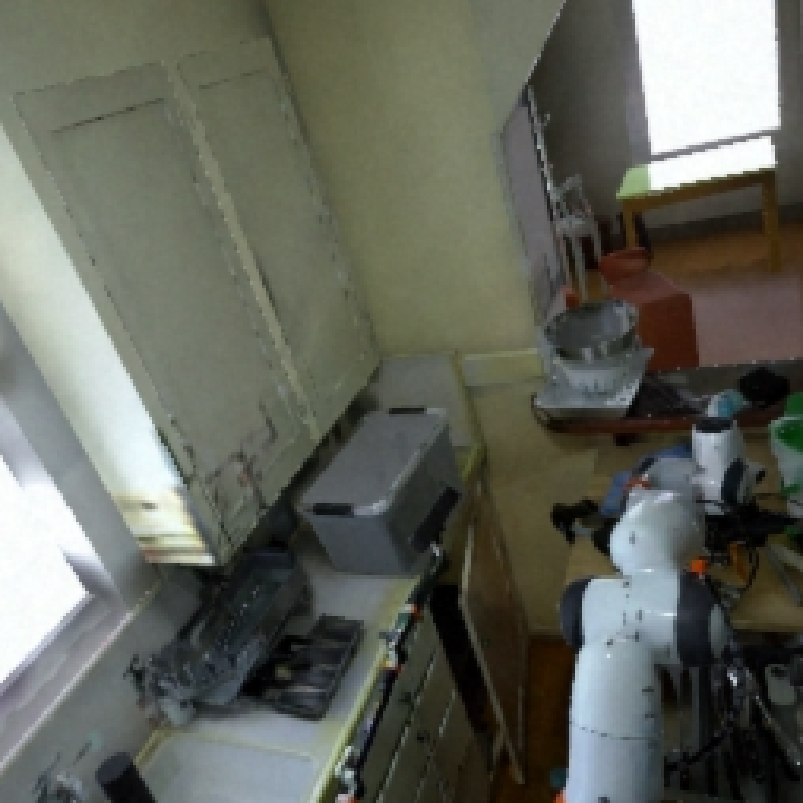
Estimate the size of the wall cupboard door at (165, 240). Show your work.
Physical size ≈ 95.8 cm
Edge pixels: (86, 79), (284, 483)
Apparent size = √((284 - 86)² + (483 - 79)²) = 450 px
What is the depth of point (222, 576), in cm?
180.4
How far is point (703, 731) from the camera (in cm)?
142.3
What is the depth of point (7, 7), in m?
1.173
